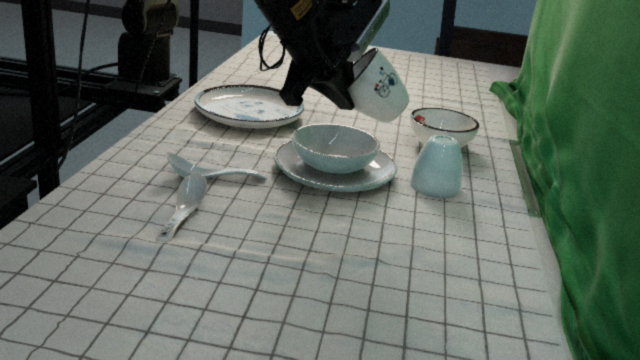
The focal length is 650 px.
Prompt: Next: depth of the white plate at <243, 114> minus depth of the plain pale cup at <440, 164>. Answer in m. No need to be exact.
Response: 0.21 m

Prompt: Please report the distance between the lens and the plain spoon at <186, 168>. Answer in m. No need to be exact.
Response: 0.90 m

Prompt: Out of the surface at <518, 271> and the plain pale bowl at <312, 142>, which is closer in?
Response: the surface at <518, 271>

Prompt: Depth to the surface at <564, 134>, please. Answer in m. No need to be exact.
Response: 0.91 m

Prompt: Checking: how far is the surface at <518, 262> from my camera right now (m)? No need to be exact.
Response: 0.78 m

